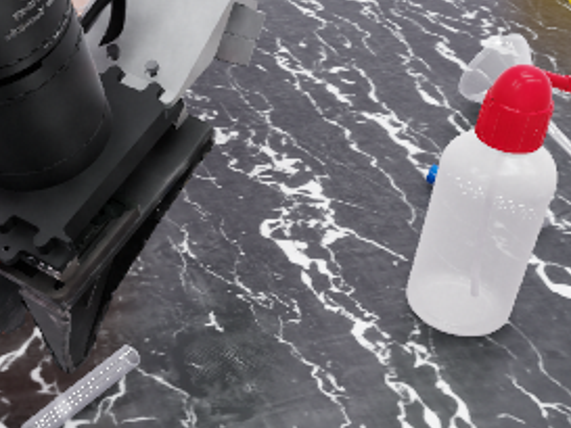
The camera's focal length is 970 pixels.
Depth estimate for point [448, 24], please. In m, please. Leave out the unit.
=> 0.899
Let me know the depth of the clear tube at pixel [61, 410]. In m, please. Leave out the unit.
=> 0.448
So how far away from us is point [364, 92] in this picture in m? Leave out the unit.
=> 0.772
